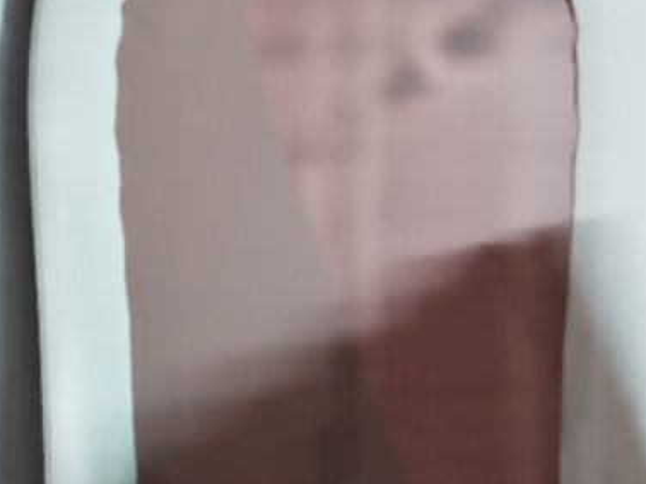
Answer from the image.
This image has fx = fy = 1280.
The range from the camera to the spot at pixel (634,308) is 4.2 inches.
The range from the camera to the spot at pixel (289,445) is 4.2 inches.
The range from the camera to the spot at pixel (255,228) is 4.3 inches.
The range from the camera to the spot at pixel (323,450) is 4.2 inches.
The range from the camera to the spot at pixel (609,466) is 4.2 inches.
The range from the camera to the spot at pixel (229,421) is 4.3 inches.
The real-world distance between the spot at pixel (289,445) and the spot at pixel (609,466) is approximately 1.0 inches.
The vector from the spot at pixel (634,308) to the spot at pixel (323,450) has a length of 1.1 inches.
